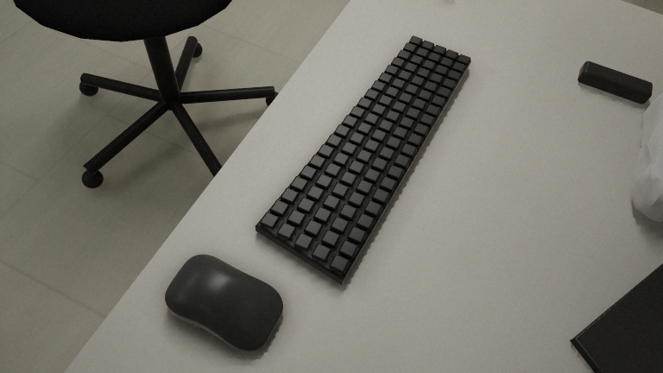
Give me the range from the camera to the mouse located at (224, 313). Report lengths in millimeters. Leave out the unit. Answer: 390
Where along the depth axis is the keyboard located at (348, 167), counting from the camera? Report lengths in millimeters. Leave out the unit. Answer: 502
Which object has the greater depth, the spot at (619, 370) or the spot at (392, 92)? Answer: spot at (392, 92)
Roughly how far is the keyboard located at (348, 167) from the spot at (404, 88) in the actual scene? Report lengths in millimeters. Leave out the unit. Answer: 141
How far is the mouse located at (224, 313) from the spot at (619, 370)? Report lengths in millimeters. Leave out the unit. Answer: 342
